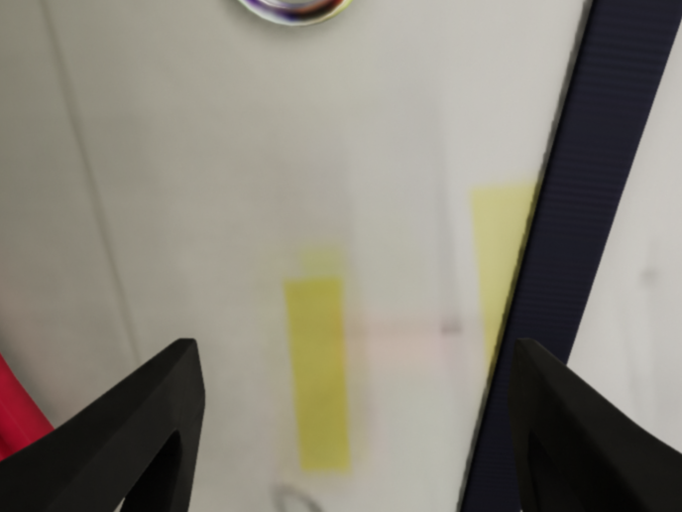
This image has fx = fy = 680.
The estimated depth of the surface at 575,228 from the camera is 14 centimeters.
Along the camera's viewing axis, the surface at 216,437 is 18 centimeters out.
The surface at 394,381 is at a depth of 17 centimeters.
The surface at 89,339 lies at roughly 16 centimeters from the camera.
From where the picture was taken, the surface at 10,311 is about 16 centimeters away.
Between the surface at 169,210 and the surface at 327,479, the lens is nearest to the surface at 169,210.
